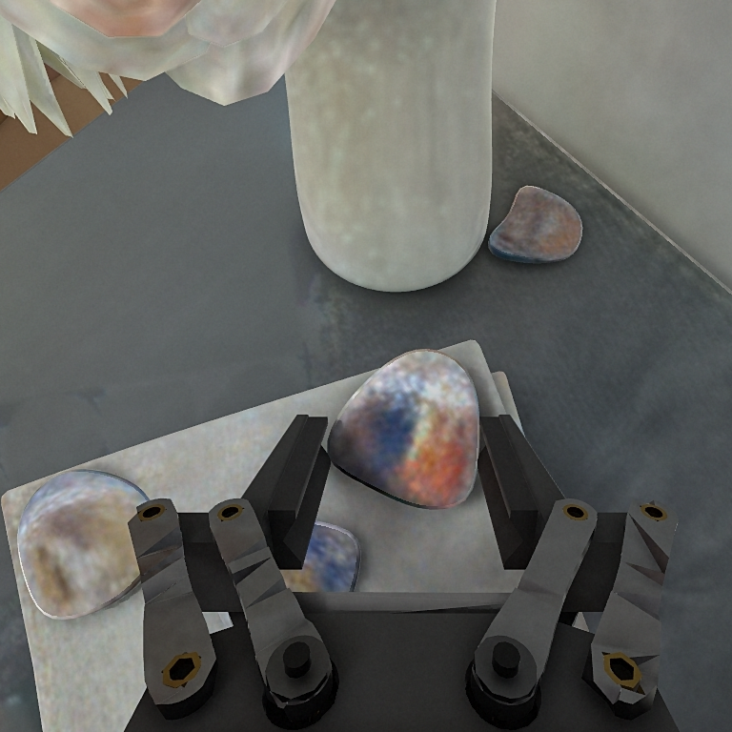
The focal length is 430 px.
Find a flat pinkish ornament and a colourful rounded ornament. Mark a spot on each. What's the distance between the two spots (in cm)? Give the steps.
Flat pinkish ornament: pixel (533, 239), depth: about 29.4 cm
Colourful rounded ornament: pixel (437, 430), depth: about 17.1 cm
Gap across the image: about 13.4 cm
Depth gap = 29.4 - 17.1 = 12.3 cm
Distance = sqrt(gap across the image^2 + depth gap^2) = sqrt(13.4^2 + 12.3^2) = 18.2 cm
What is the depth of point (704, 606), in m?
0.255
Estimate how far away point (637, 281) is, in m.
0.293
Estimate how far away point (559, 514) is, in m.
0.108
